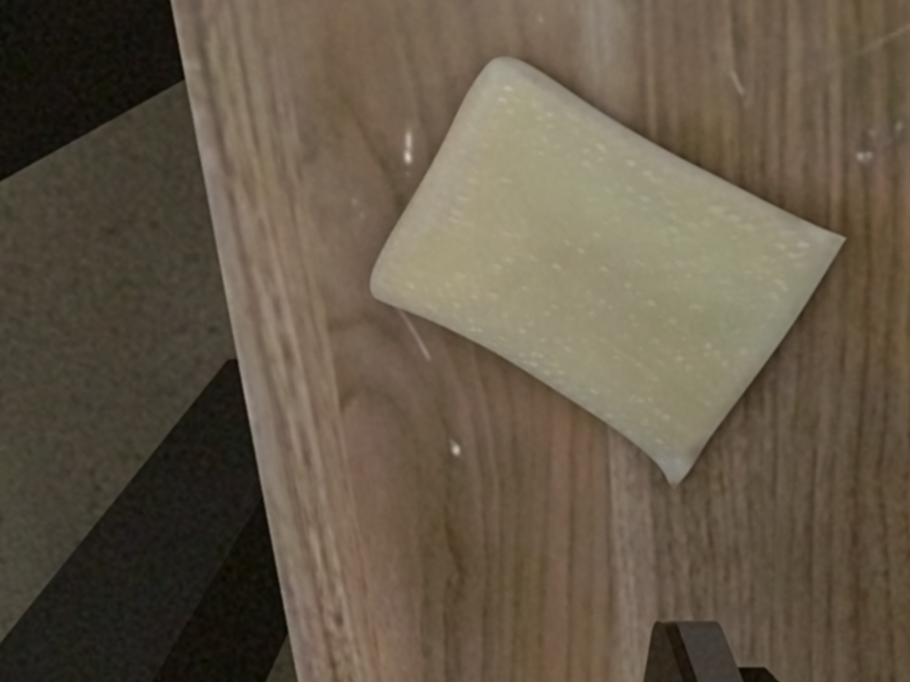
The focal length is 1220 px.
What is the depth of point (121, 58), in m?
0.84
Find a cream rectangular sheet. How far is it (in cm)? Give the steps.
Pixel: (632, 330)
Edge pixels: (432, 162), (763, 365)
Span in the image = sqrt((763 - 432)^2 + (365 - 162)^2) = 388 px
Physical span: about 10.1 cm
Depth = focal length * physical span / span in the image = 1220 * 10.1 / 388 = 31.8 cm
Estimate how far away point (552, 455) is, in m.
0.36
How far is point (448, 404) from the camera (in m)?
0.36
